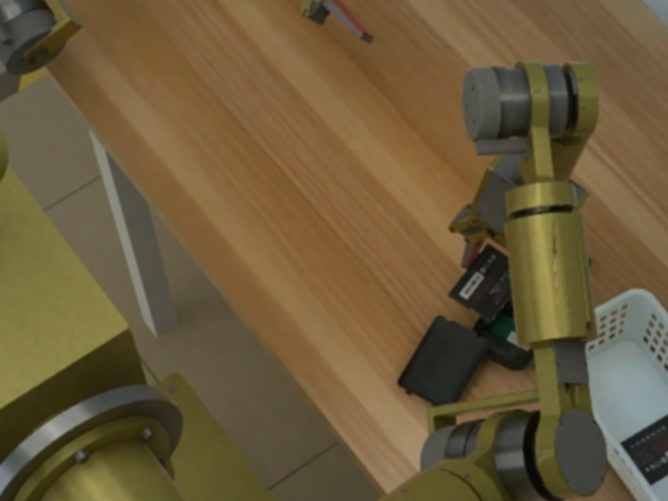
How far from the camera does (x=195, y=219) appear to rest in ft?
6.395

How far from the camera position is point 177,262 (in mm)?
2775

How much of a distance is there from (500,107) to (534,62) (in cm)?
5.5

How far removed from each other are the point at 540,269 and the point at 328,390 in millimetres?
437

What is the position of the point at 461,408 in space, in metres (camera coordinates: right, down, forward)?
(0.109, 0.134, 1.526)

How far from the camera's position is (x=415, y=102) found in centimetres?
201.4

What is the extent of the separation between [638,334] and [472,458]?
1.415ft

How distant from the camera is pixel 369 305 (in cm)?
188.6

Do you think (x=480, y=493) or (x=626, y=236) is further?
(x=626, y=236)

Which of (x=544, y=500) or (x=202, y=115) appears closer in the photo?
(x=544, y=500)

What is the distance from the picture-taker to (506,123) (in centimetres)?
148.5

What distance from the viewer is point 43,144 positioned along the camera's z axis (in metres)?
2.896

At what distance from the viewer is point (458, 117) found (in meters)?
2.001

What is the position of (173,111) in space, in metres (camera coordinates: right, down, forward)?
(-0.181, -0.157, 2.022)

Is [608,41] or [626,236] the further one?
[608,41]

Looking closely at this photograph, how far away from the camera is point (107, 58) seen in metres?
2.063

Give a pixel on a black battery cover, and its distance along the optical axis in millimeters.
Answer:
(444,372), 1825 millimeters

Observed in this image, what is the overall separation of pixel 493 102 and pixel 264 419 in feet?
4.060
